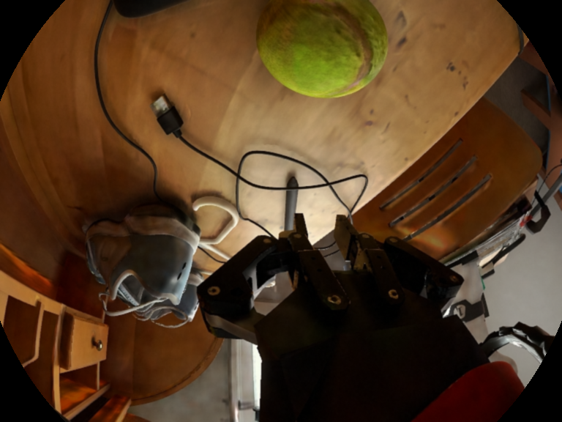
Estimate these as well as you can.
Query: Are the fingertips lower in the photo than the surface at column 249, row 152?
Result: yes
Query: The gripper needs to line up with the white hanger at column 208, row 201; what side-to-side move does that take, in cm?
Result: left 10.6
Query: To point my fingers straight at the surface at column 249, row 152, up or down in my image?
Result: up
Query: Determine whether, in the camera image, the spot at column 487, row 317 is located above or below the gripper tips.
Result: below
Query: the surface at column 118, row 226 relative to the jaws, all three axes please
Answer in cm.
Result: left 23.6, down 2.2, forward 3.3
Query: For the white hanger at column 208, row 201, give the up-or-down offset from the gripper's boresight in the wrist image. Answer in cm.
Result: up 0.6
